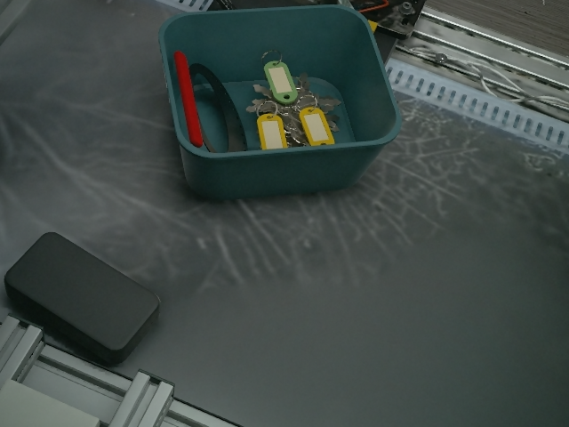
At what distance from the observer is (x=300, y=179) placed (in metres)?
0.878

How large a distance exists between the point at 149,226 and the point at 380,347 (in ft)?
0.720

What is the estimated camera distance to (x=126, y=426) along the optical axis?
2.439ft

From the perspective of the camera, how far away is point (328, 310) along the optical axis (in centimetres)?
84.5

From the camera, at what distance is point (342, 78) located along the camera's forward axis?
3.175 ft

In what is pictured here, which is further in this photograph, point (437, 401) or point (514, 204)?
point (514, 204)

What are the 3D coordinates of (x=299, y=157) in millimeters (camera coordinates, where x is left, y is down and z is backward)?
(-12, -47, -841)

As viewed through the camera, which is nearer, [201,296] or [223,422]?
[223,422]

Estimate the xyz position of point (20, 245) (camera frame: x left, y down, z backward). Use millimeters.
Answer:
(219, 27, -842)

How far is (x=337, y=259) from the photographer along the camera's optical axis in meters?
0.875

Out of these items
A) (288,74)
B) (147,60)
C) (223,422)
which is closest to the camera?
(223,422)

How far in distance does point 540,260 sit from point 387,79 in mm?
208

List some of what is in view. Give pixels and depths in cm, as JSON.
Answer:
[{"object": "key tag", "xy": [286, 85], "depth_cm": 91.2}, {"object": "black case", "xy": [43, 285], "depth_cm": 79.3}]

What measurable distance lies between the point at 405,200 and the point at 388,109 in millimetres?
91

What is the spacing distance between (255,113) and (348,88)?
0.091m

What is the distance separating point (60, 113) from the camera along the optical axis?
0.927 m

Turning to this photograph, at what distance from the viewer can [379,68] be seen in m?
0.895

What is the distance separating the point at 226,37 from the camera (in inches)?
36.51
